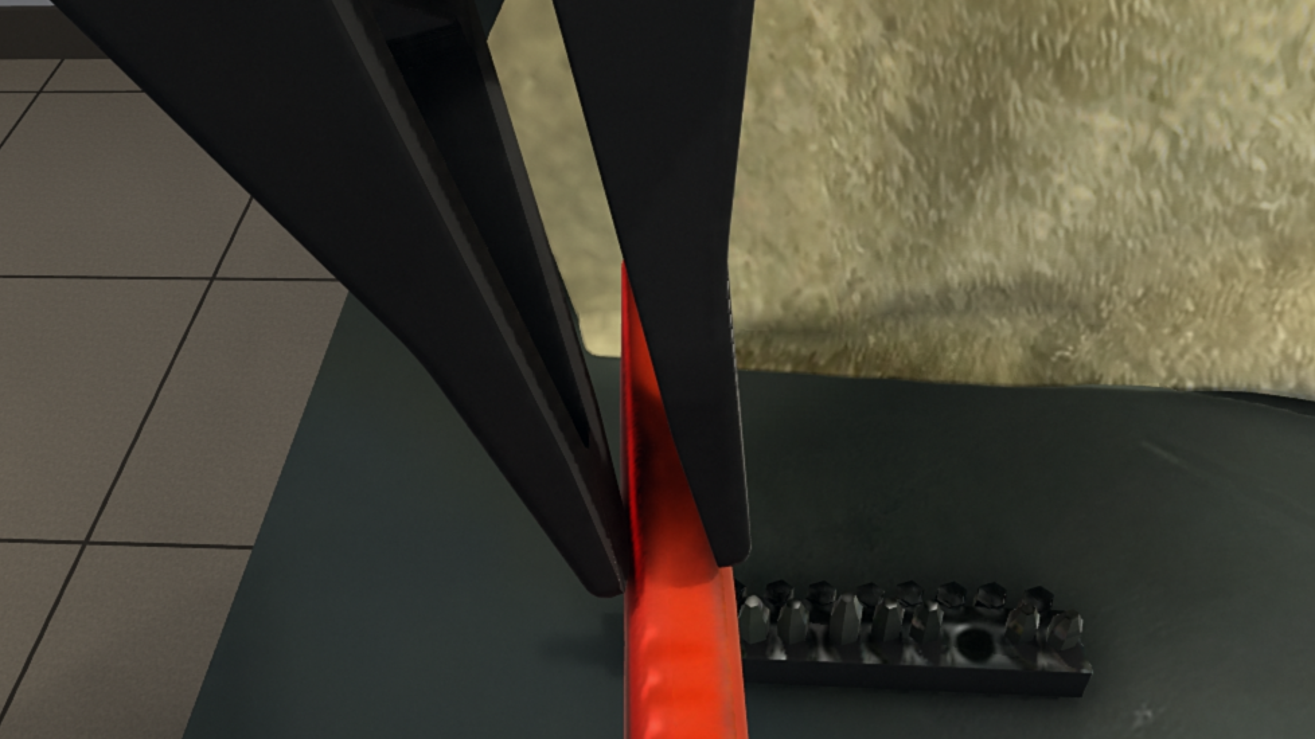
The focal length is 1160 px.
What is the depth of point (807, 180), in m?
0.261
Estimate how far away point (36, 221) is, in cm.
152.5
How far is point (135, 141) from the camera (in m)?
1.625
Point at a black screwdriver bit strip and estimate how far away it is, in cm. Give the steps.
Pixel: (834, 656)
Edges: (910, 690), (914, 581)
Apparent size = sqrt((914 - 910)**2 + (690 - 581)**2) = 109 px
Real size ~ 2.1 cm
Depth = focal length * real size / apparent size = 1160 * 2.1 / 109 = 22.3 cm
